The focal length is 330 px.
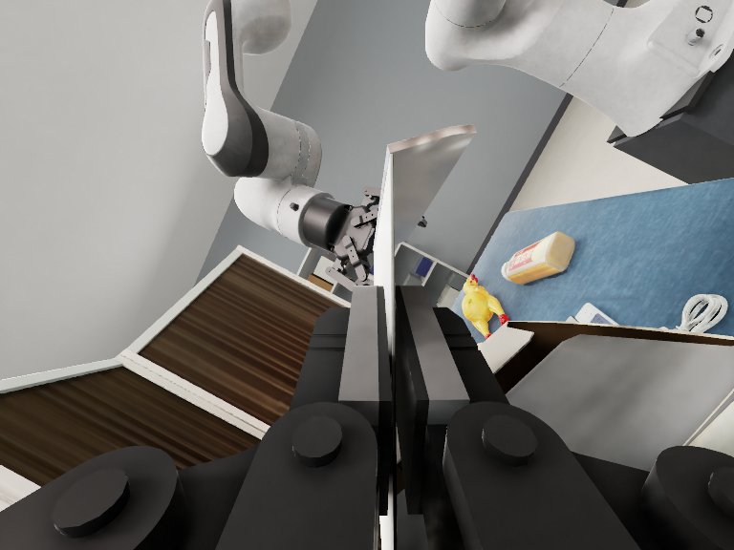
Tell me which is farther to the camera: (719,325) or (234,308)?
(234,308)

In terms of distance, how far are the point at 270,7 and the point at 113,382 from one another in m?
0.841

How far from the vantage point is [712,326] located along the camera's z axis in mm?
266

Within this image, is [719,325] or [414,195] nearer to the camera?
[414,195]

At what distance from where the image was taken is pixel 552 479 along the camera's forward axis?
0.100 ft

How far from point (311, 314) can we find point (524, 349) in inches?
41.54

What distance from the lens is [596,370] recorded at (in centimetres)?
7.9

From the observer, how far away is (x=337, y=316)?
6.7 centimetres

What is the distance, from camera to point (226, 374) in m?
0.948

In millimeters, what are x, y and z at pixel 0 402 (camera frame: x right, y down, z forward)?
(-616, 214, 558)

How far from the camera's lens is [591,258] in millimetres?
473

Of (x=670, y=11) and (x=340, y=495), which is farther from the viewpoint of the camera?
(x=670, y=11)

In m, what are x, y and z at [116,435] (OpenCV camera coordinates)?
(-0.466, 0.299, 0.617)

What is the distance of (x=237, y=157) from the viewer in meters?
0.431

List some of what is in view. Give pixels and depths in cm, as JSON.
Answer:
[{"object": "yellow rubber chicken", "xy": [473, 303], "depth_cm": 70.7}, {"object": "white coiled usb cable", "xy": [710, 299], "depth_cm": 27.0}, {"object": "beige bottle", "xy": [550, 249], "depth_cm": 52.2}]

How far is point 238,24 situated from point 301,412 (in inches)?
22.72

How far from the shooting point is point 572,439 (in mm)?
67

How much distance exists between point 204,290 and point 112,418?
49.8cm
